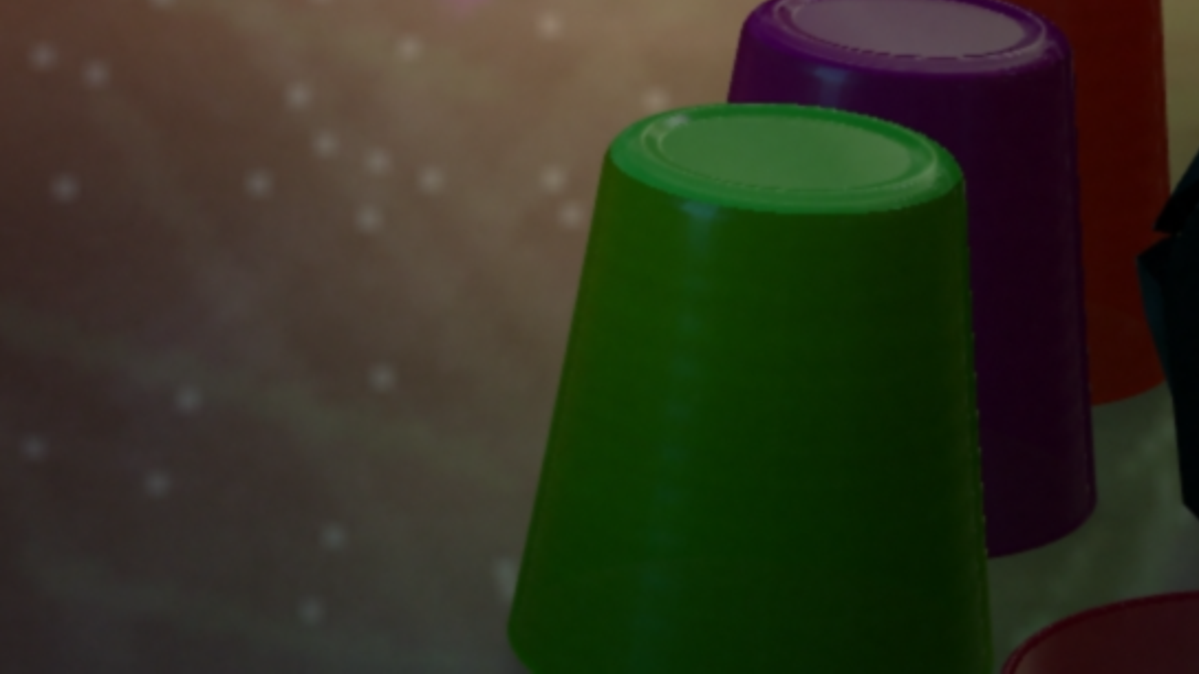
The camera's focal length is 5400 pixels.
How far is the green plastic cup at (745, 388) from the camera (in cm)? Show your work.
Actual size ≈ 6.5 cm
Edges: (558, 388), (976, 388)
Size in pixels = 976 − 558 = 418 px
Depth = focal length × actual size / size in pixels = 5400 × 6.5 / 418 = 84.0 cm
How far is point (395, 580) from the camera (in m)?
0.878
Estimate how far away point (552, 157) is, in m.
1.106
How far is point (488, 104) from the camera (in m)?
1.140
